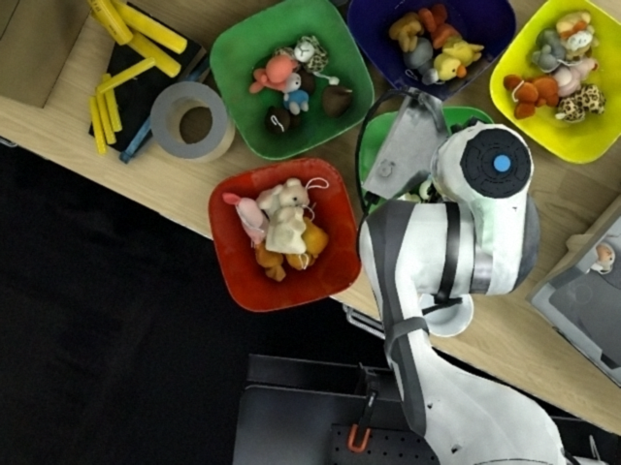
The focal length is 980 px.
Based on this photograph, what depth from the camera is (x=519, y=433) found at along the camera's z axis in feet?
2.840

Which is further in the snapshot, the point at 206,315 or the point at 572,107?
the point at 206,315

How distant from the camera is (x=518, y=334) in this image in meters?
1.449

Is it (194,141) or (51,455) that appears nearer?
(194,141)

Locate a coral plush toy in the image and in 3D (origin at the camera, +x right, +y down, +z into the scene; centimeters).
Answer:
[283,64], at (-3.7, -23.5, 137.1)

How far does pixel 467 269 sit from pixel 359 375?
2.470 ft

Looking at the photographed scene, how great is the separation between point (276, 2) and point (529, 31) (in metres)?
0.364

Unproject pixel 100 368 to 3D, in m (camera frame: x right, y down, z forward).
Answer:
(-0.498, 0.323, 2.327)

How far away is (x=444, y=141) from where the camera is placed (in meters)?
1.096

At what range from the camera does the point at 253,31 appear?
1378 millimetres

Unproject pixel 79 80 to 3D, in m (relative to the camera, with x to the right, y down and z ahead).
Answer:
(-0.336, -0.220, 1.425)

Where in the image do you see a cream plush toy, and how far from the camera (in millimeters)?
(277,202), 1403 millimeters

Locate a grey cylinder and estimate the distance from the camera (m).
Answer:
[181,92], 1.273 m

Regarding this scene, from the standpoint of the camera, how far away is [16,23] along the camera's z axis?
115.5 cm

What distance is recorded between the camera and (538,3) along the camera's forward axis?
4.688 feet

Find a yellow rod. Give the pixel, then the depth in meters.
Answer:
(105, 121), 1.308 meters

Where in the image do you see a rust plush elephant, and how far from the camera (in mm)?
[529, 93], 1392 mm

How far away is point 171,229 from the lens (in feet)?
7.596

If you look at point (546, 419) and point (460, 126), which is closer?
point (546, 419)

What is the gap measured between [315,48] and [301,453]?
0.637m

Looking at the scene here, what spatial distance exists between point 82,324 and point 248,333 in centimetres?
39.3

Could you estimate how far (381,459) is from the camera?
1555 mm
